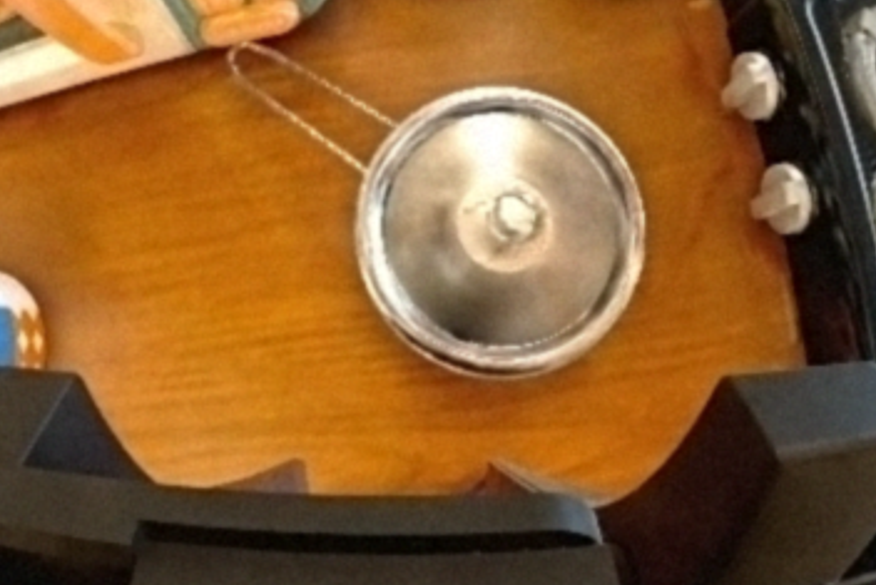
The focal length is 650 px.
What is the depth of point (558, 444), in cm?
23.2
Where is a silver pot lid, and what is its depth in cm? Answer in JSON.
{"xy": [513, 220], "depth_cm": 20.0}
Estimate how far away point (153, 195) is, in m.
0.245
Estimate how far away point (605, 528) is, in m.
0.074
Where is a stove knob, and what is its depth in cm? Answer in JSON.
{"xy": [792, 215], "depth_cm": 22.4}
